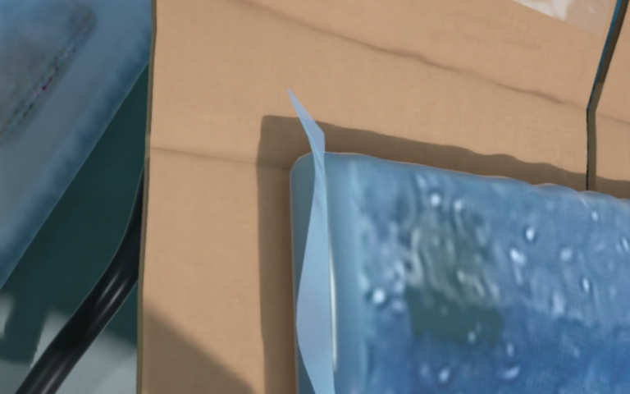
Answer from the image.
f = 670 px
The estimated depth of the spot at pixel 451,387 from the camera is 12 cm.
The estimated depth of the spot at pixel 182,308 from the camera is 11 cm.
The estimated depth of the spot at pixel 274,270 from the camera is 12 cm.
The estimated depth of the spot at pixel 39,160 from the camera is 26 cm.
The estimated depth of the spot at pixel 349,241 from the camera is 11 cm.
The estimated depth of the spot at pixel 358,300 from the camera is 11 cm.
